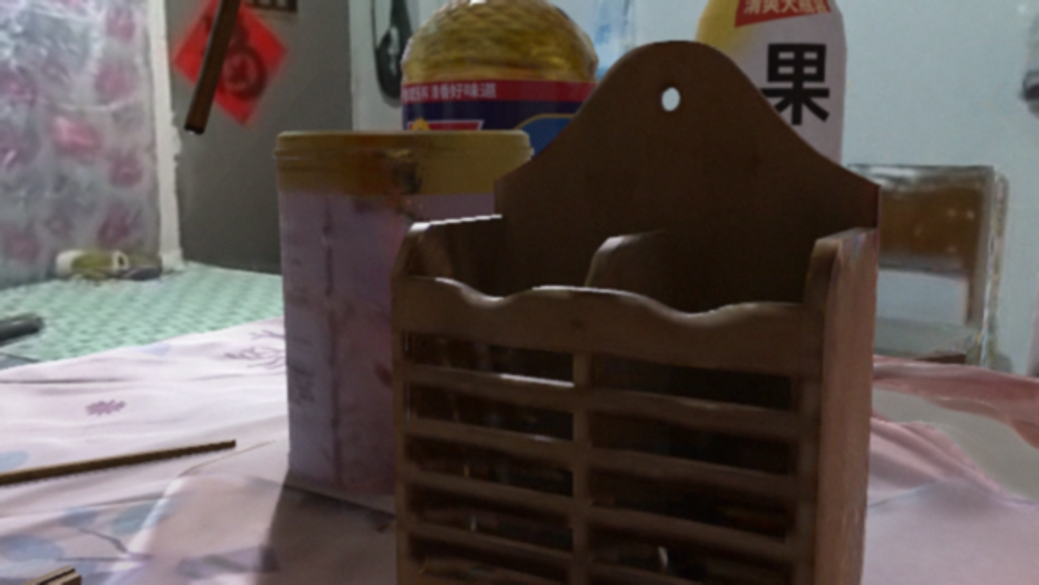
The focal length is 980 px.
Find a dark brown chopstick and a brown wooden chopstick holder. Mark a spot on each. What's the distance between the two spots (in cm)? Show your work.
Dark brown chopstick: pixel (197, 106), depth ≈ 30.3 cm
Brown wooden chopstick holder: pixel (653, 381), depth ≈ 32.8 cm
Offset across the image ≈ 17.0 cm
Depth offset = 32.8 − 30.3 = 2.5 cm
Total distance = √(offset across the image² + depth offset²) = √(17.0² + 2.5²) = 17.2 cm
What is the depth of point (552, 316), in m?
0.288
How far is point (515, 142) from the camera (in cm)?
47.1
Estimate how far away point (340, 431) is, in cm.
46.4
